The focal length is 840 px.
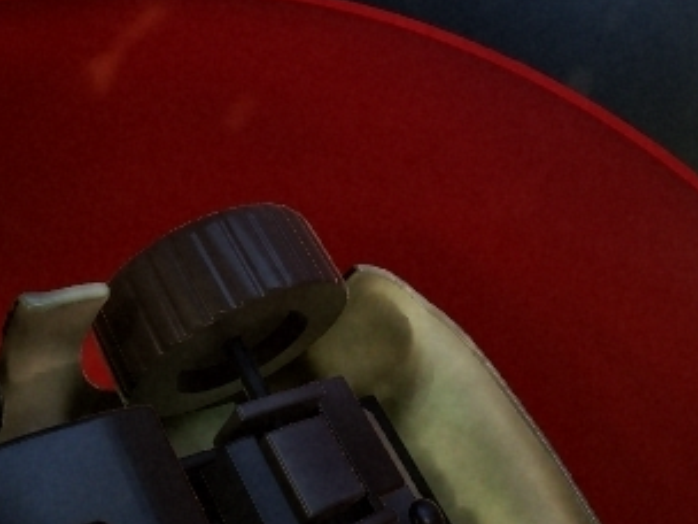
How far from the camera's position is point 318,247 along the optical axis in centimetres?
8.0

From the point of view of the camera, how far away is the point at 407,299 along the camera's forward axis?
93 millimetres

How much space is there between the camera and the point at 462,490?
93 millimetres

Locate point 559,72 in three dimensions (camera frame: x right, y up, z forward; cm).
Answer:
(3.1, 2.8, 12.8)

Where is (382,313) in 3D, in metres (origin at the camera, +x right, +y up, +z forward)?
(0.004, -0.006, 0.095)

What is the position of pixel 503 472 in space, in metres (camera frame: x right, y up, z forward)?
(0.016, -0.022, 0.091)

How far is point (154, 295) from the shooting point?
70 millimetres

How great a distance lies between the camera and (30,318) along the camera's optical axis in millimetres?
63

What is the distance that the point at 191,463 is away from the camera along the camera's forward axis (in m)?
0.069

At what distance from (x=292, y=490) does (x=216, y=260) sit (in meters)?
0.020

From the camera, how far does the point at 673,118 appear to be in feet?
0.416

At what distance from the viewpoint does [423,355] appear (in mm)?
94

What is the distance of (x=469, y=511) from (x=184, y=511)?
0.043 meters

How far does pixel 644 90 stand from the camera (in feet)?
0.420
